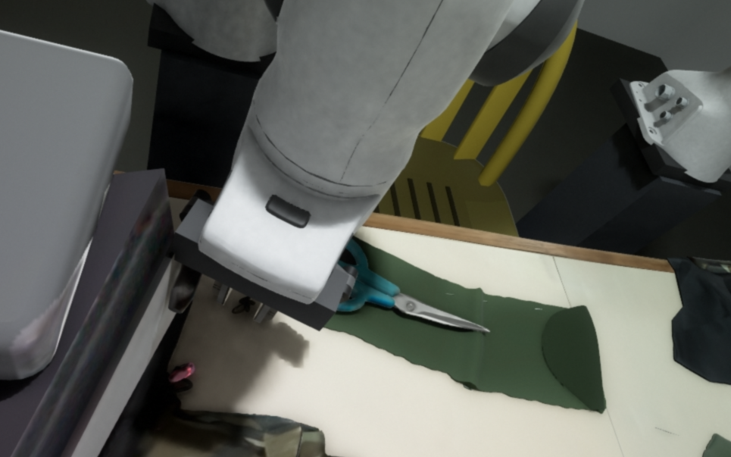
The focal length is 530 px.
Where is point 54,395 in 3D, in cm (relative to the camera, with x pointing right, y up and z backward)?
(-12.0, -6.4, -19.5)

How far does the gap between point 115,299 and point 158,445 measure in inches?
6.87

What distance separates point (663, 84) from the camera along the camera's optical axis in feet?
2.958

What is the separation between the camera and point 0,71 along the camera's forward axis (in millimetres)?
222

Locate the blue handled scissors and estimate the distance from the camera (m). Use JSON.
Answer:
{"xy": [368, 288], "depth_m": 0.499}

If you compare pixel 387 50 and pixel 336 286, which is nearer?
pixel 387 50

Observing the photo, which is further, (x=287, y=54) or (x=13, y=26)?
(x=13, y=26)

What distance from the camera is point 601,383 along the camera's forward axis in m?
0.565

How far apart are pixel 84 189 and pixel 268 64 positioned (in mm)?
450

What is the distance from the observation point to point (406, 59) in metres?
0.202

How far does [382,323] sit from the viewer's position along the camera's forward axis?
49.7 centimetres

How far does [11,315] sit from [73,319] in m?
0.042

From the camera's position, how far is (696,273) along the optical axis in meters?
0.752

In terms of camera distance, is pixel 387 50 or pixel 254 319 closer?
pixel 387 50

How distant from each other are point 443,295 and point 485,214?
0.609 meters

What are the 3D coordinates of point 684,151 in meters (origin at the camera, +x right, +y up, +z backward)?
(0.504, 0.120, -0.872)

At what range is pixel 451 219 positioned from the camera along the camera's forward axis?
1085 mm

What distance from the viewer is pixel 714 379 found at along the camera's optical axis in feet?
2.119
